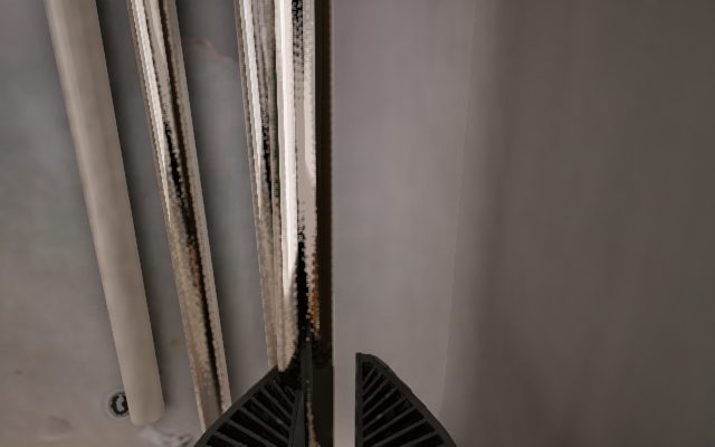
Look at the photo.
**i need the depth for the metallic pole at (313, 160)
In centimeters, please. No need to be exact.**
Roughly 11 centimeters from the viewpoint.

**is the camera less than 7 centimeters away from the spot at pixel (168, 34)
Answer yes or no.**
No

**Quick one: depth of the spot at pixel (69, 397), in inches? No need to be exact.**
Estimated at 9 inches.

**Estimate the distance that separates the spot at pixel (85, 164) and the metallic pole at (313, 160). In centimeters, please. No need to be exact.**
My estimate is 11 centimeters.

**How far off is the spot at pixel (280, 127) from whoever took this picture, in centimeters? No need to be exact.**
The camera is 11 centimeters from the spot at pixel (280, 127).

